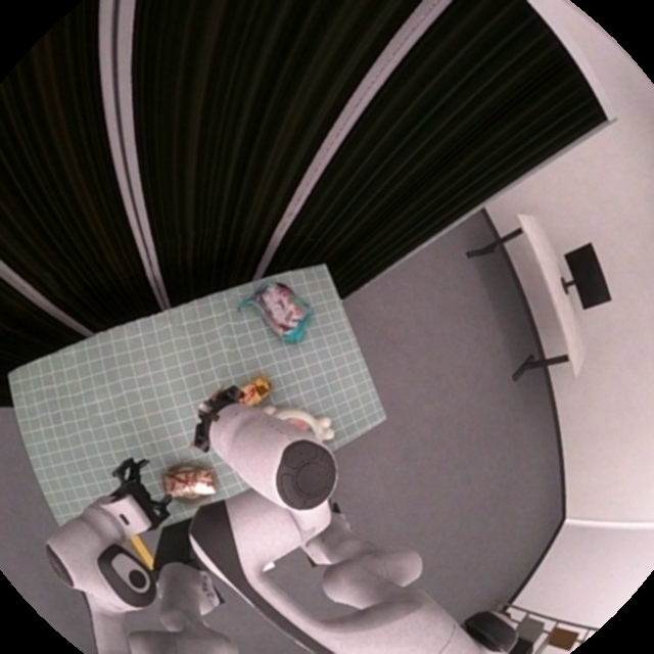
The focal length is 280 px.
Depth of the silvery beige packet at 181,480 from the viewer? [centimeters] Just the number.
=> 60.9
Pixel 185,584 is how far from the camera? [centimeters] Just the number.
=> 46.9
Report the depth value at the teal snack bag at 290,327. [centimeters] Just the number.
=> 87.1
